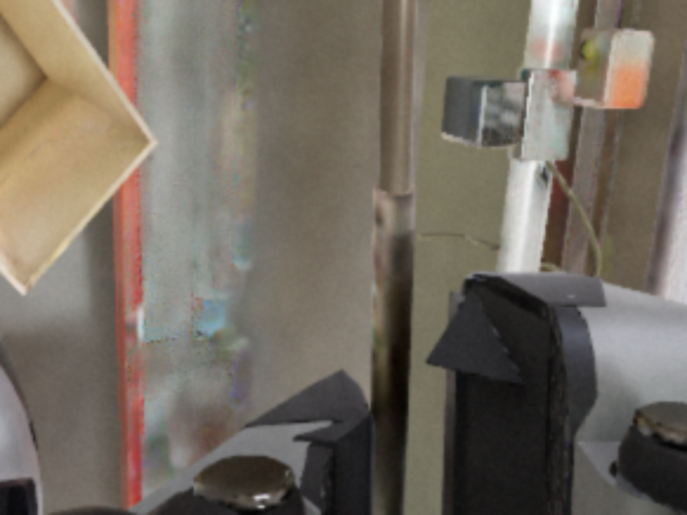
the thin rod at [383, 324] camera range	9.9 cm
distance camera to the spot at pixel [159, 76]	75.2 cm
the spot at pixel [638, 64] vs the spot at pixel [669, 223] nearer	The spot at pixel [638, 64]
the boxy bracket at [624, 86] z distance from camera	29.4 cm
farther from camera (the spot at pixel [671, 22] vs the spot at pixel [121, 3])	The spot at pixel [121, 3]
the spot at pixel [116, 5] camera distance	70.5 cm
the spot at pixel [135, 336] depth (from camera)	81.9 cm
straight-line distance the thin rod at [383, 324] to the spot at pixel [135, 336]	76.0 cm
